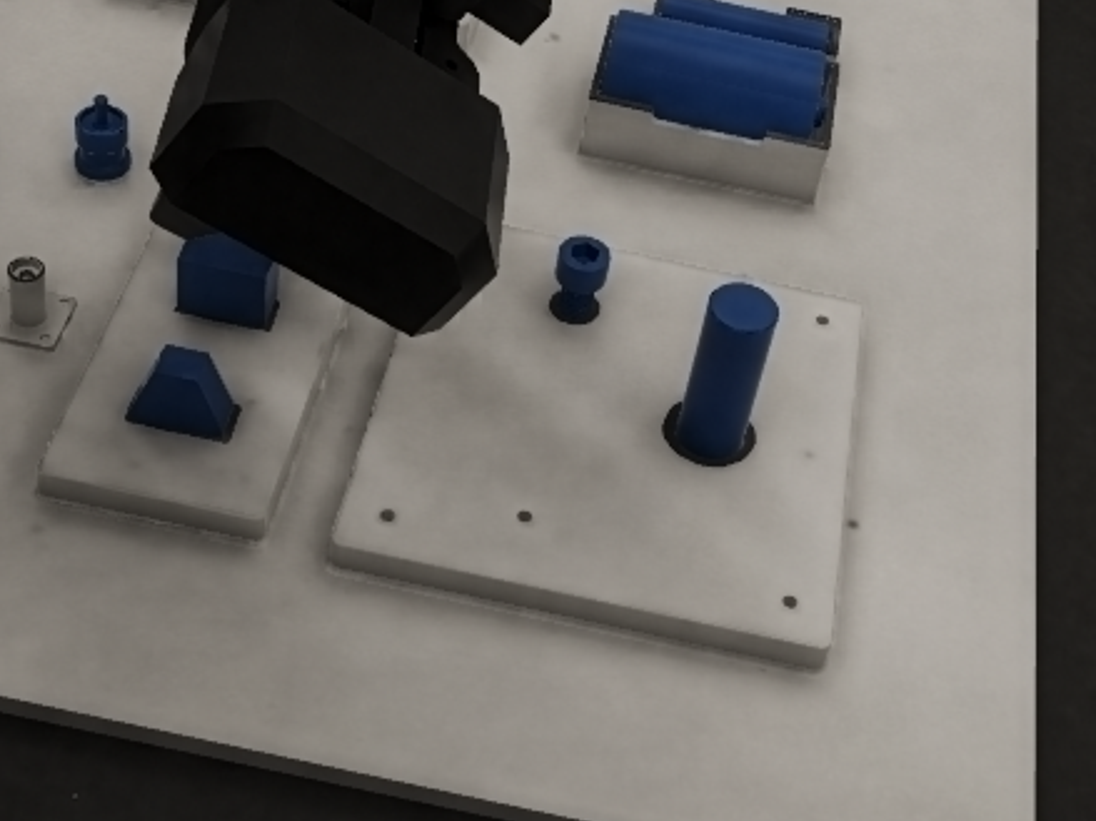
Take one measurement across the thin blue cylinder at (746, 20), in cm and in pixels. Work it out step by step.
Physical size ≈ 4.9 cm
Endpoints: (661, 2), (828, 38)
Apparent size = sqrt((828 - 661)^2 + (38 - 2)^2) = 171 px
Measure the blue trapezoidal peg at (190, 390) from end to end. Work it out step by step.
Physical size ≈ 2.1 cm
Endpoints: (142, 380), (231, 399)
Apparent size = sqrt((231 - 142)^2 + (399 - 380)^2) = 91 px
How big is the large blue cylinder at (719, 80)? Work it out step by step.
Physical size ≈ 6.2 cm
Endpoints: (606, 56), (825, 103)
Apparent size = sqrt((825 - 606)^2 + (103 - 56)^2) = 224 px
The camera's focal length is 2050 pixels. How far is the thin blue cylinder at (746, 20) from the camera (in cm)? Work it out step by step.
Distance from the camera = focal length * physical size / apparent size = 2050 * 4.9 / 171 = 58.7 cm
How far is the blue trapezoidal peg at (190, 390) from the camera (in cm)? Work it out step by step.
Distance from the camera = focal length * physical size / apparent size = 2050 * 2.1 / 91 = 47.3 cm
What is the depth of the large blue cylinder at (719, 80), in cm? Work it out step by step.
Distance from the camera = focal length * physical size / apparent size = 2050 * 6.2 / 224 = 56.7 cm
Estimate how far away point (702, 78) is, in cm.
54.7
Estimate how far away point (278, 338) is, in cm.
48.3
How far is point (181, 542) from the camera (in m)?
0.447
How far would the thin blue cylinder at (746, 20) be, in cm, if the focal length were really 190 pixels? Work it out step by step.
Distance from the camera = focal length * physical size / apparent size = 190 * 4.9 / 171 = 5.4 cm
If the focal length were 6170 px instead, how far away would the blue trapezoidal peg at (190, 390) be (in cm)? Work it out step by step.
Distance from the camera = focal length * physical size / apparent size = 6170 * 2.1 / 91 = 142.4 cm
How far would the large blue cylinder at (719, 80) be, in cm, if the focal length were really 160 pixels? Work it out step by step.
Distance from the camera = focal length * physical size / apparent size = 160 * 6.2 / 224 = 4.4 cm
